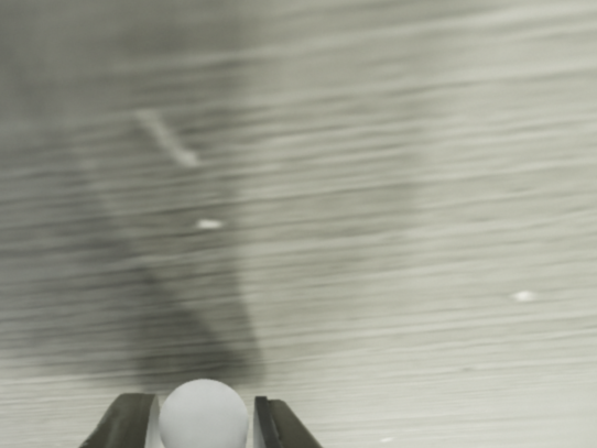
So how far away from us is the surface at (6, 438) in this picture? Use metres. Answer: 0.17 m.
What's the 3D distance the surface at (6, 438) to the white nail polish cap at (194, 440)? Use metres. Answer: 0.08 m.
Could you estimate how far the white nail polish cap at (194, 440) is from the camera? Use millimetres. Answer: 120 mm.
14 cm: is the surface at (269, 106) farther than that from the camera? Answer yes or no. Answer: No.
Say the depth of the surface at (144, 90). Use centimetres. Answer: 8 cm.
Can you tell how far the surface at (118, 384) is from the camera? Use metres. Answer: 0.15 m.
